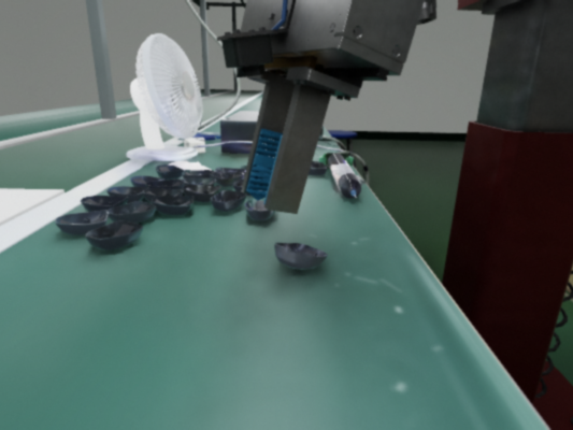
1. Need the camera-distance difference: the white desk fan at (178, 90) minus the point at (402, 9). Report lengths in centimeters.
46.9 cm.
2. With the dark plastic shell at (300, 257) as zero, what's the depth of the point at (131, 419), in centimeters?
-11.5 cm.
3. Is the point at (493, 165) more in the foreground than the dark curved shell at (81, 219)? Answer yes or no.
No.
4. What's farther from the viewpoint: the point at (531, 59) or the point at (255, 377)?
The point at (531, 59).
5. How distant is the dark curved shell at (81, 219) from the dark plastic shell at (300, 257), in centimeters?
23.4 cm.
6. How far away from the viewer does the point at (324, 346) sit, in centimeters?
22.3 cm.
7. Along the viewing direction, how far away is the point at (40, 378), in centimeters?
19.7 cm.
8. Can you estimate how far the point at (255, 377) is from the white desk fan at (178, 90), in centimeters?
57.5 cm.
